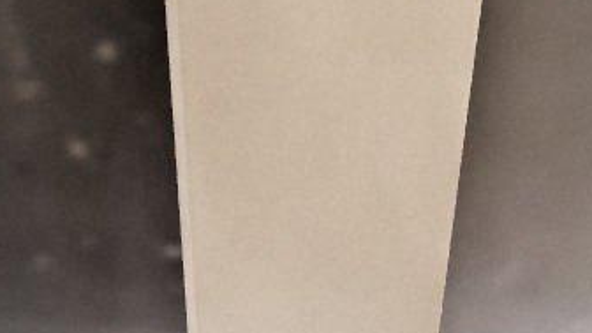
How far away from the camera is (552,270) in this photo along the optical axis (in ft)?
0.339

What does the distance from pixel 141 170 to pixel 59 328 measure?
3.9 cm

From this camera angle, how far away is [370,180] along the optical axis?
76 millimetres

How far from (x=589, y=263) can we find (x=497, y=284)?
0.016m

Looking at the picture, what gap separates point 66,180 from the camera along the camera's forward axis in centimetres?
10.0

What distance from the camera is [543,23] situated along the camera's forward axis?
87 mm

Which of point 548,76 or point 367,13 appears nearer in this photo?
point 367,13

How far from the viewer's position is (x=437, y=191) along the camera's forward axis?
76 mm

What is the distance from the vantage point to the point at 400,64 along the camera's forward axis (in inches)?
2.74

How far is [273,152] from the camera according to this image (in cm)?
7.5

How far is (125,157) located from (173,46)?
34 millimetres

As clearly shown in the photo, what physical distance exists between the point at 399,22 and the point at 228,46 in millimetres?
20

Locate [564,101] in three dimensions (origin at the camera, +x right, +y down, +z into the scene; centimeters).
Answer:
(4.2, -1.0, 9.1)

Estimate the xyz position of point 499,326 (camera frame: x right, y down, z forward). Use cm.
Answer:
(3.7, 2.9, 10.8)

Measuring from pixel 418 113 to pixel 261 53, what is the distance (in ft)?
0.067

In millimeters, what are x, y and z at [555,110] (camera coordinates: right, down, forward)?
(41, -9, 92)

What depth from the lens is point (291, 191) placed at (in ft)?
0.251

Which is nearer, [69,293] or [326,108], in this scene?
[326,108]

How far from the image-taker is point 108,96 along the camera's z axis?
9.4 cm

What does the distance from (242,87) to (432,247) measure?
0.109ft
